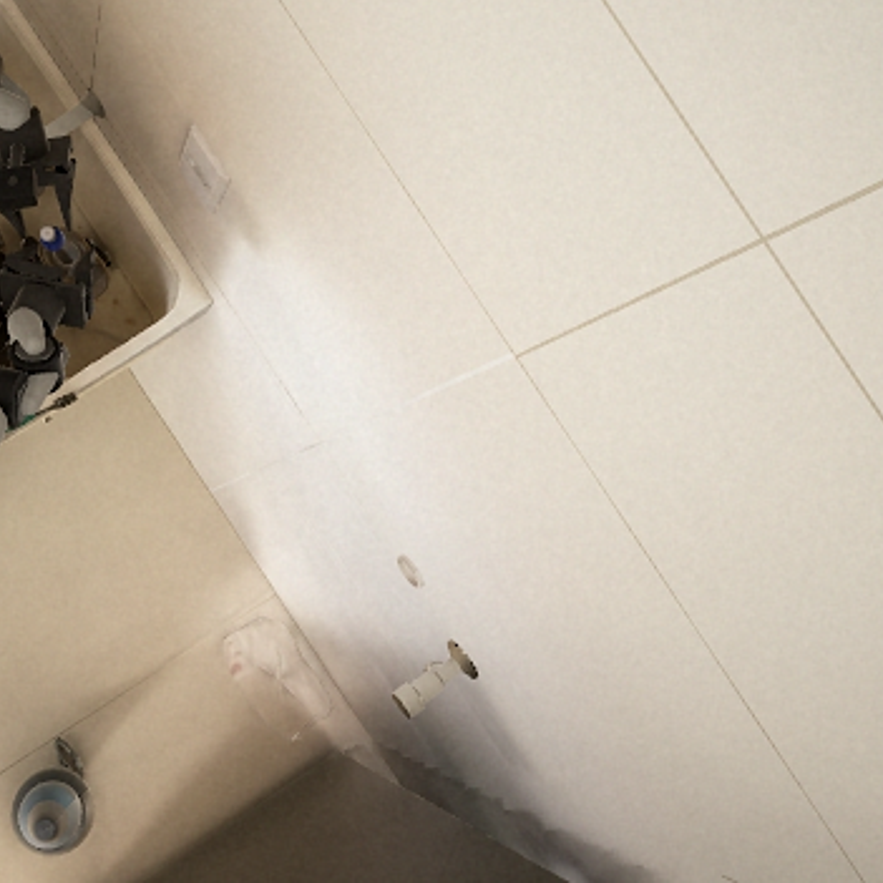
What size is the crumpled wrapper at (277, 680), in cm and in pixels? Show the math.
Physical size ≈ 24.9 cm
Endpoints: (243, 626), (308, 729)
Apparent size = √((308 − 243)² + (729 − 626)²) = 122 px
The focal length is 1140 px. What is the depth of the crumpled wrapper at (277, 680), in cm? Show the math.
Distance from the camera = focal length × physical size ÷ apparent size = 1140 × 24.9 ÷ 122 = 232.7 cm
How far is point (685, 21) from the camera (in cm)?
53.0
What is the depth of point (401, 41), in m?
0.751
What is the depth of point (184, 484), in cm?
235.6
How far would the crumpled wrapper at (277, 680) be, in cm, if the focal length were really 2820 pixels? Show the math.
Distance from the camera = focal length × physical size ÷ apparent size = 2820 × 24.9 ÷ 122 = 575.6 cm
